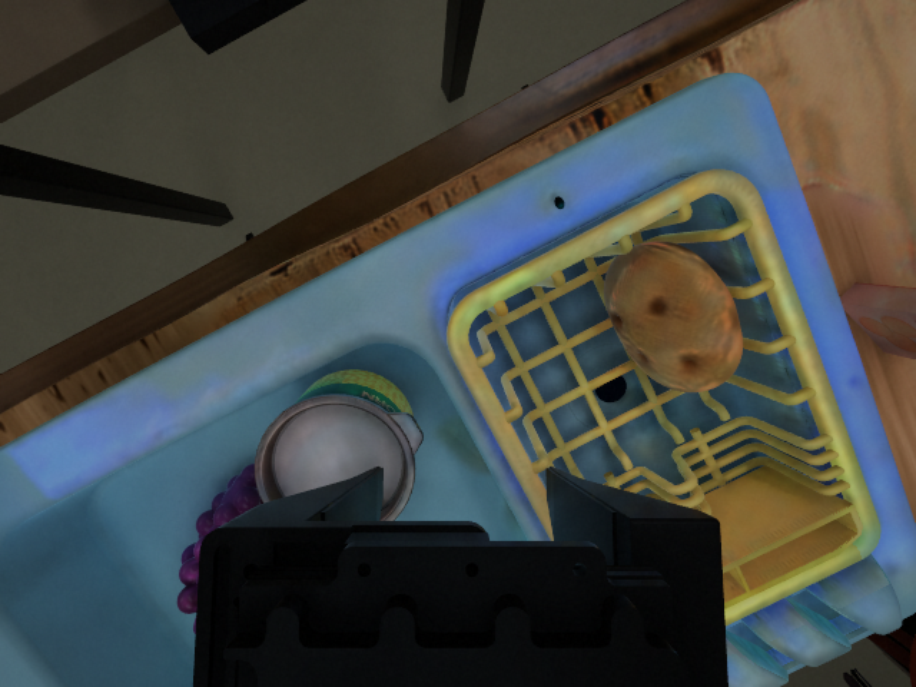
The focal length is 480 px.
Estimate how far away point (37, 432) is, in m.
0.186
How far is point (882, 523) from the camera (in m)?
0.215
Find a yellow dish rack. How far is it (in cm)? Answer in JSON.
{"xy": [759, 528], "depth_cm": 21.5}
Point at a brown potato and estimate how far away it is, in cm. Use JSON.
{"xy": [654, 325], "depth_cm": 20.1}
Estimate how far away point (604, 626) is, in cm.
8.7
